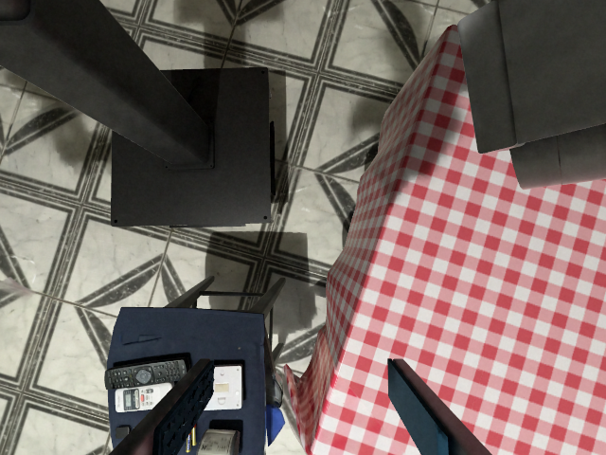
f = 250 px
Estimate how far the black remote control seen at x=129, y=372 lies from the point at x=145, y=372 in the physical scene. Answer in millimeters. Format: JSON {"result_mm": 39}
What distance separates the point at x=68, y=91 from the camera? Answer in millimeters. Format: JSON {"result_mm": 455}
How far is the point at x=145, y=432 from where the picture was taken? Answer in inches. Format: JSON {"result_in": 3.3}
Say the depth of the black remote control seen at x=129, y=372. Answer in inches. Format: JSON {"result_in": 22.1}
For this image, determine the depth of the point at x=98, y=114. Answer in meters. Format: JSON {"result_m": 0.537}
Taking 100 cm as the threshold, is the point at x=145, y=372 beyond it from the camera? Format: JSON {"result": false}
